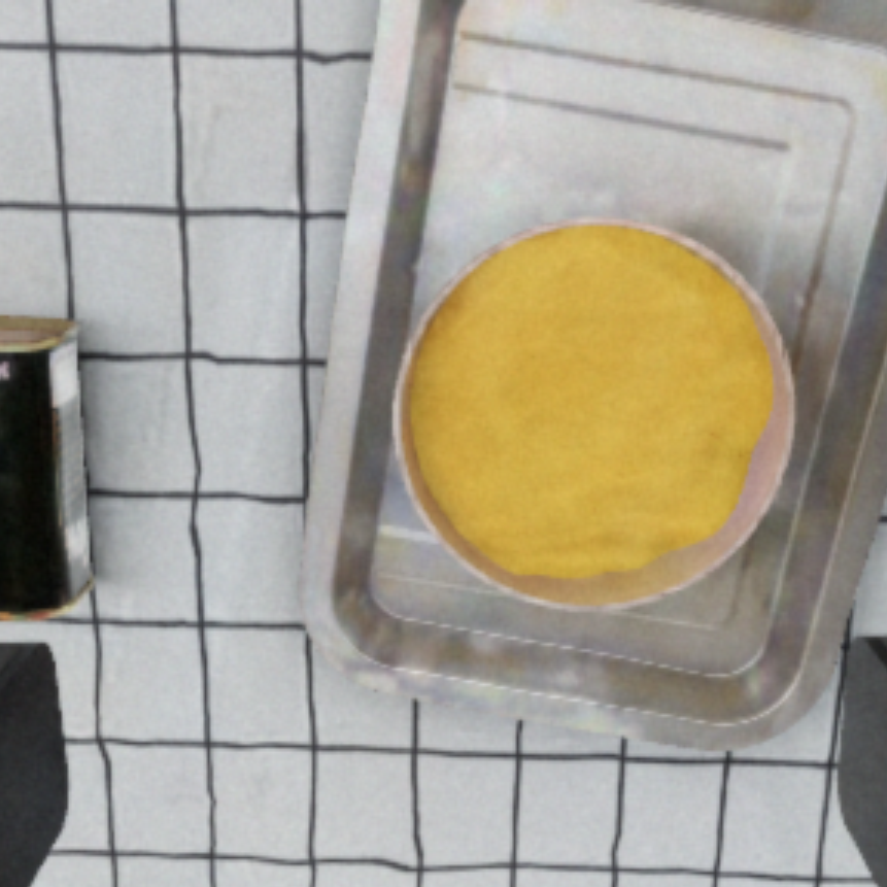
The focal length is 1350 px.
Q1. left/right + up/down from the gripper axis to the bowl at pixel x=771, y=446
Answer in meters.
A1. It's 0.092 m right and 0.031 m down.

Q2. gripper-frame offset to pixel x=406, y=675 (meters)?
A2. It's 0.019 m left, 0.119 m down and 0.287 m forward in the gripper's frame.

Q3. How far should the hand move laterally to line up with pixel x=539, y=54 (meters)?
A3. 0.023 m right to line up with pixel x=539, y=54.

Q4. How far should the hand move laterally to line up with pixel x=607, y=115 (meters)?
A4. 0.044 m right to line up with pixel x=607, y=115.

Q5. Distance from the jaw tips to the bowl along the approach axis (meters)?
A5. 0.254 m more.

